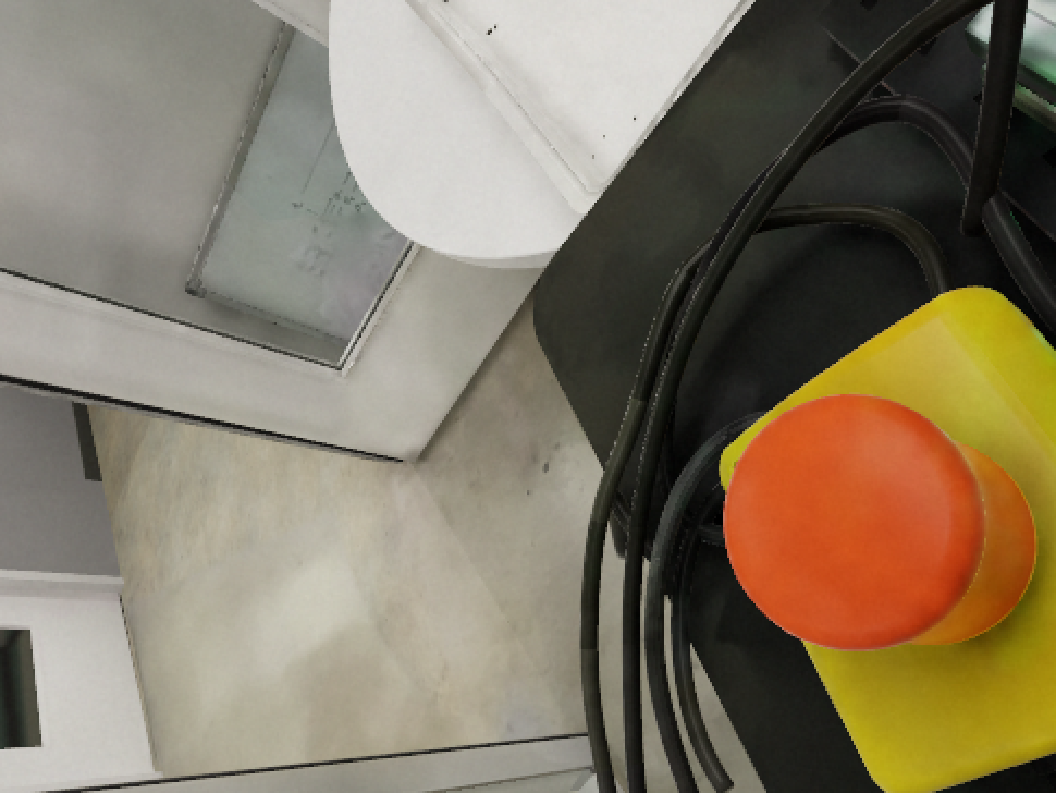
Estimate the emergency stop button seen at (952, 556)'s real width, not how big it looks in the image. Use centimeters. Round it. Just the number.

5

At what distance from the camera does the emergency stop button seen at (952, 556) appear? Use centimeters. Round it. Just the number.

10

